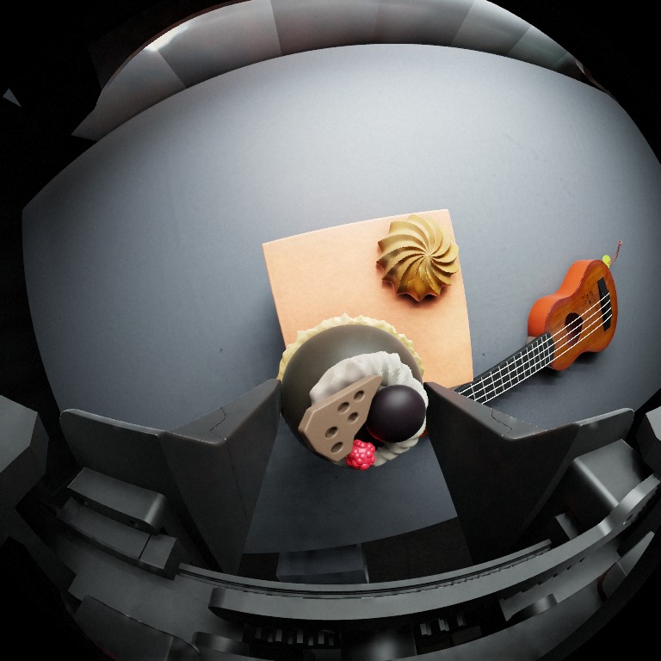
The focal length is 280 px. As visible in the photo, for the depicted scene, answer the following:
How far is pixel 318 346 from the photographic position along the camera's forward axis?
0.096 metres

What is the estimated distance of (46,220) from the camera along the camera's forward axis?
212 millimetres

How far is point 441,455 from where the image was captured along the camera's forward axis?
3.39 inches

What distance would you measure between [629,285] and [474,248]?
0.311 m

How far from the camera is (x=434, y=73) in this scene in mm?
195

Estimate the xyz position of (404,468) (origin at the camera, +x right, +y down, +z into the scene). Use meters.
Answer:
(0.081, 0.152, 0.272)

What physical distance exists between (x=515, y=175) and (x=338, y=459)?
31.6cm

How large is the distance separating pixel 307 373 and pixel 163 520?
2.50 inches

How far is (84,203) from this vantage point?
0.213 metres

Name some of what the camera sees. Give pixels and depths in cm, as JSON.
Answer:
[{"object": "toy tart", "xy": [370, 408], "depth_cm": 7.8}, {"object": "orange brown guitar", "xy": [588, 289], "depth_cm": 20.8}, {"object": "swirl cookie", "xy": [432, 253], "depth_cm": 11.9}]

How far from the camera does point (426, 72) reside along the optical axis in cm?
19.5

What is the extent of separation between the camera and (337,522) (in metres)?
0.286

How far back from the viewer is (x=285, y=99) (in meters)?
0.203

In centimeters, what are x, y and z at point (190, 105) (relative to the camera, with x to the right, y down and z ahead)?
(-14.8, -23.9, 19.9)

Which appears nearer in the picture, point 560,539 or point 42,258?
point 560,539

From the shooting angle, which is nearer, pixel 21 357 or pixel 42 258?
pixel 42 258

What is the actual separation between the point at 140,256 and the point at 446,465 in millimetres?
299

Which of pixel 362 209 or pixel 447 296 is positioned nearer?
pixel 447 296
